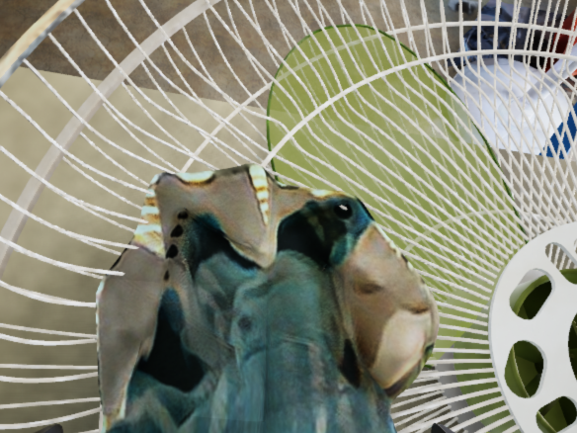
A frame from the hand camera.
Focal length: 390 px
Range to the teal checked rag at (x=202, y=365) (centimeters)? Leave out the unit.

10.9

Camera-wise, the spot at (x=532, y=52) or the spot at (x=512, y=367), which is closer?

spot at (x=512, y=367)

Estimate the real-world distance between the teal checked rag at (x=202, y=365) and the spot at (x=172, y=287). (Unit: centimeters) Leave out the unit.

3.2

What's the depth of the spot at (x=288, y=309) in this frame (centimeters)? Leave out the unit.

11.7

Tell me the distance from the viewpoint to the spot at (x=172, y=287). (Unit: centimeters) Leave out the unit.

13.1

If I'm looking through this camera, how far away is the spot at (x=118, y=353) (centimeters)? Leave out the unit.

11.2

Checking: how far is the spot at (x=284, y=431) from my camera right now (centimeters)? Leave out the unit.

9.8

